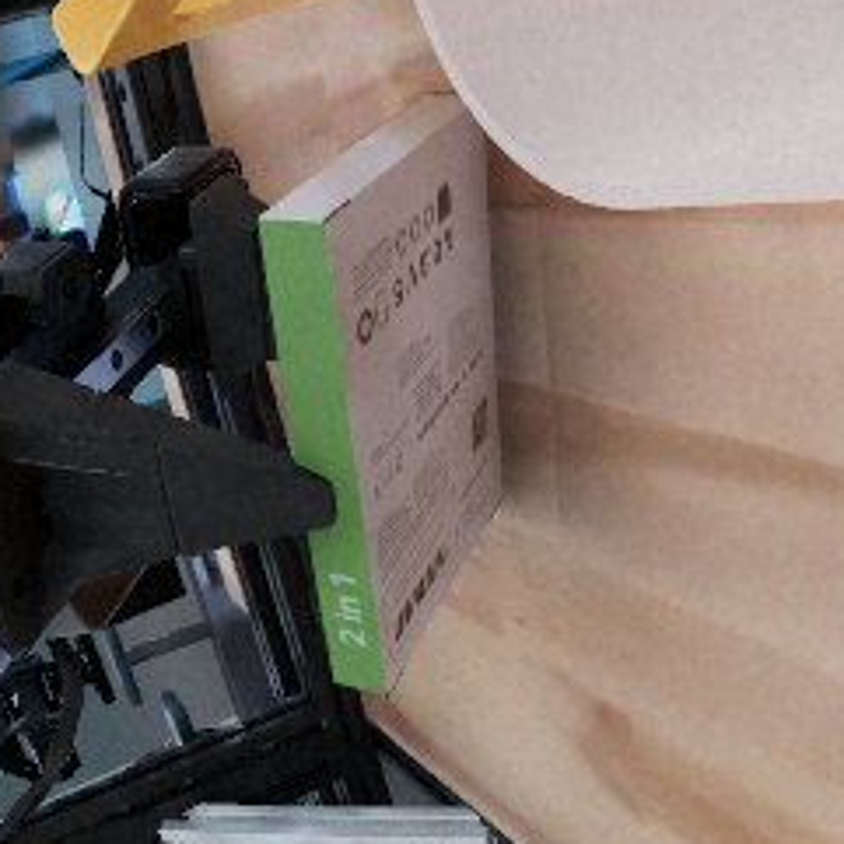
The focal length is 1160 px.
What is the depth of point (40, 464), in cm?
22.8
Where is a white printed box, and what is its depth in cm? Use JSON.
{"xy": [379, 243], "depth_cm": 21.6}
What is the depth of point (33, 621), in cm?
23.7
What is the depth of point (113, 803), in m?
0.461
